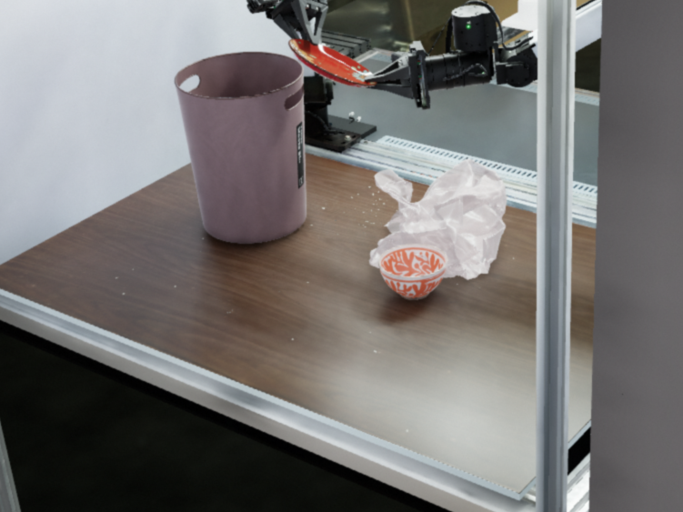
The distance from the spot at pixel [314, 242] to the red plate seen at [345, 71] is 0.33 metres.
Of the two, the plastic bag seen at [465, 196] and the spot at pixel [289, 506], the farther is the spot at pixel [289, 506].
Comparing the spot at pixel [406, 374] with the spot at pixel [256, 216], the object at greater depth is the spot at pixel [256, 216].
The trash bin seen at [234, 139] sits 2.29 metres from the camera.
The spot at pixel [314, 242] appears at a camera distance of 2.40 metres.
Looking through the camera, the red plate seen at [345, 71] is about 2.24 metres away.
